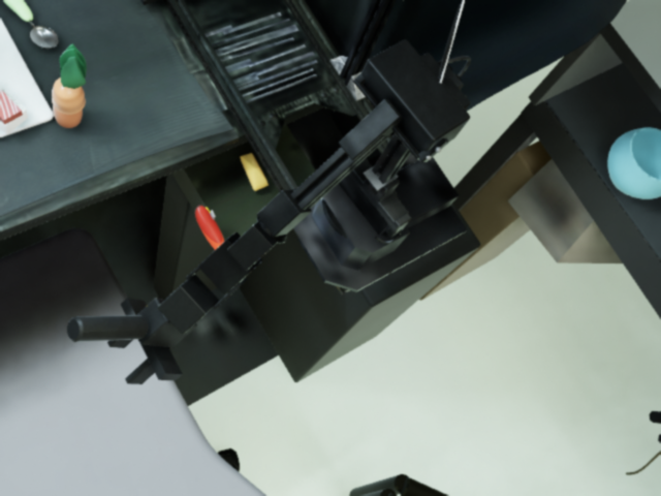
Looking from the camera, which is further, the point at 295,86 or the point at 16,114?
the point at 295,86

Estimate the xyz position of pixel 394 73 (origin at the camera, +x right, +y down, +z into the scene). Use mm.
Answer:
(57, -155, 685)

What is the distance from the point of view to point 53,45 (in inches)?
40.53

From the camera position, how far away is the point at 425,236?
3.422 ft

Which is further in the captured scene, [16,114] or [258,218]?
[16,114]

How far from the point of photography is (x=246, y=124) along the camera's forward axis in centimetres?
104.7

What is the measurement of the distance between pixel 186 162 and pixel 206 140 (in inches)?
1.63

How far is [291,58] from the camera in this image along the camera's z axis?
1130 mm

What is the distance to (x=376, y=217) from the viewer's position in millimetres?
934

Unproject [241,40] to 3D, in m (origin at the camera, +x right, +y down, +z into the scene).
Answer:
(-0.130, -0.302, 1.119)

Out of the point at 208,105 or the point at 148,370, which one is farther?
the point at 208,105

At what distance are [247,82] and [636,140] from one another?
61.0 cm

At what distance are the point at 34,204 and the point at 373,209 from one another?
0.42 m

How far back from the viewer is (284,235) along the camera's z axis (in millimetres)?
757

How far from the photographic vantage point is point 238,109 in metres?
1.05

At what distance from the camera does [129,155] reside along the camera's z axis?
100.7 cm

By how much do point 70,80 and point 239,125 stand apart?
0.782 ft
